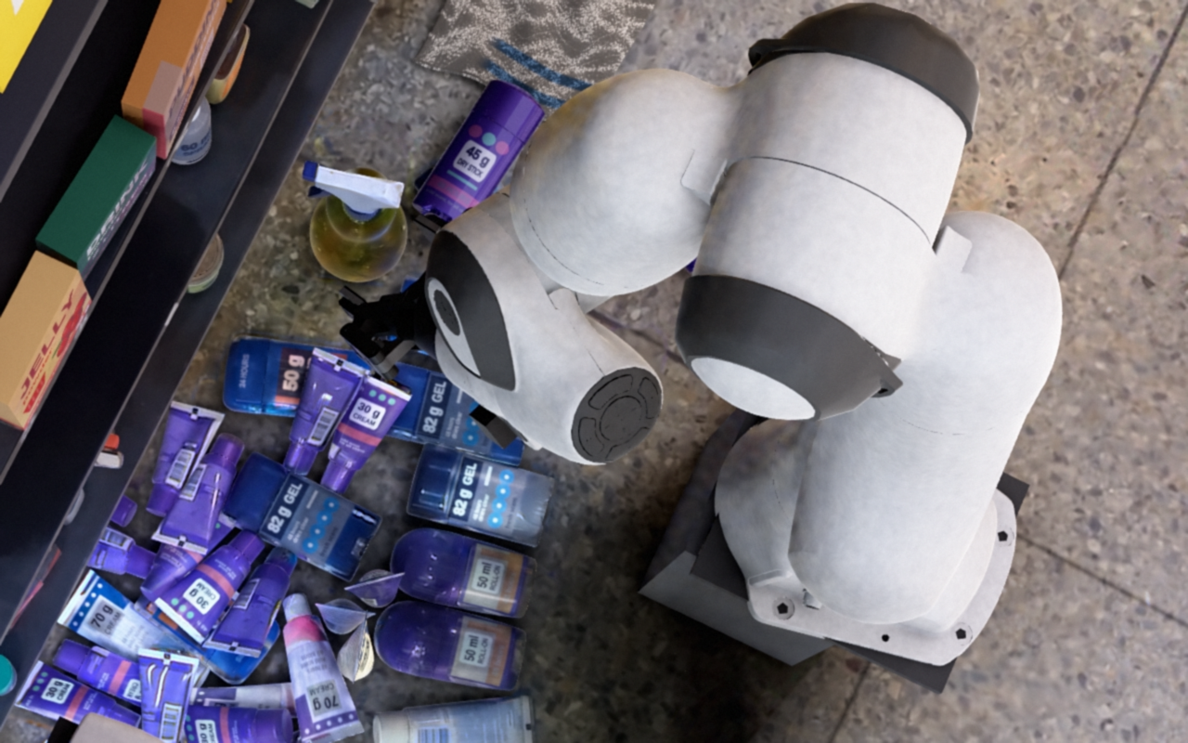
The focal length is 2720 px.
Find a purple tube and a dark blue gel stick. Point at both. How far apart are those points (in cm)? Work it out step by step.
Purple tube: at (367, 420), depth ≈ 218.7 cm
Dark blue gel stick: at (303, 516), depth ≈ 218.1 cm
Difference in the image plane ≈ 9.2 cm
Depth difference = 218.7 − 218.1 = 0.6 cm
Total distance = √(difference in the image plane² + depth difference²) = √(9.2² + 0.6²) = 9.2 cm
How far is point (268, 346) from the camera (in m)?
2.20
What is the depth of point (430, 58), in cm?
228.5
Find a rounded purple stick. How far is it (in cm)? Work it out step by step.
Pixel: (489, 665)
Opposite edges: (440, 643), (522, 661)
Size in pixels = √((522 − 440)² + (661 − 643)²) = 84 px
Real size ≈ 6.7 cm
Depth = focal length × real size ÷ size in pixels = 2720 × 6.7 ÷ 84 = 217.0 cm
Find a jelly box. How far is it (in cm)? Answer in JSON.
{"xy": [61, 289], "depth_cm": 157.3}
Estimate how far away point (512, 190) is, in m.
1.50
